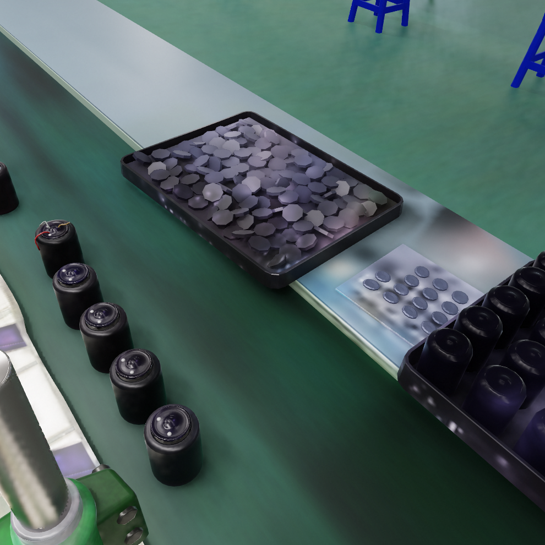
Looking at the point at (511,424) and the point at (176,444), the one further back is the point at (511,424).
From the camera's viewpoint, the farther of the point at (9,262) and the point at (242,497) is the point at (9,262).
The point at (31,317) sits 82 cm from the camera.
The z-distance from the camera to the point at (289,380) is 75 cm.
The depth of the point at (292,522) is 61 cm.
